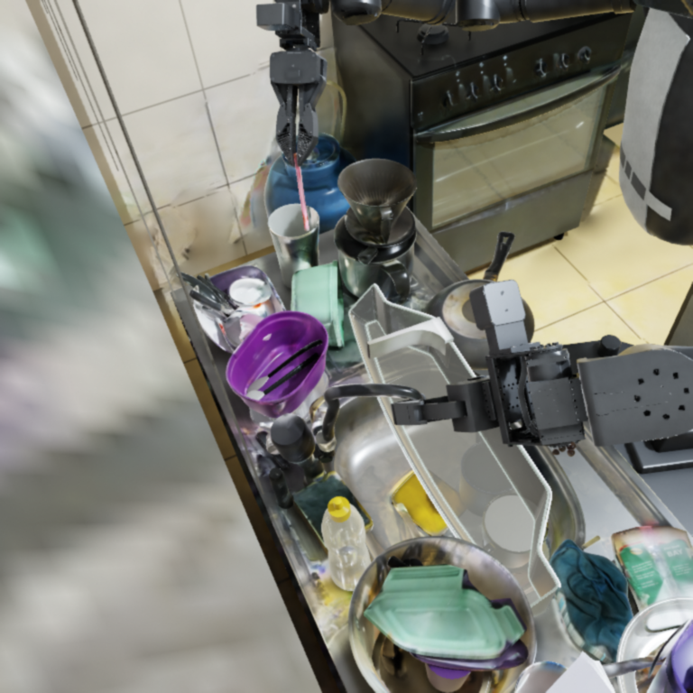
**Question:** quick check: the oven door seen at (x=470, y=177) or the black tap spout seen at (x=385, y=389) closer to cam?
**Answer:** The nearer one is the black tap spout.

**Question:** What is the distance between the camera and the mint green container seen at (x=441, y=591)? Measure in metres.
**Answer:** Its depth is about 0.89 m.

**Question:** In this picture, how far from the camera is the spot at (x=677, y=261)? Measure in metres.
**Answer:** I'd estimate 2.43 m.

**Question:** From this vantage point, how far off is the spot at (x=254, y=135)? Measure in metres.
**Answer:** 2.27 m from the camera.

**Question:** Measure how far the mint green container seen at (x=441, y=591) and the oven door seen at (x=470, y=177) are from each other. Measure in metres.
**Answer:** 1.44 m

**Question:** How far away from the viewer does the spot at (x=607, y=33) sit? Measure in metres.
**Answer:** That's 1.88 m.

**Question:** In the actual world, the black tap spout seen at (x=385, y=389) is how far from the spot at (x=254, y=135)? Measure in metres.
**Answer:** About 1.62 m apart.

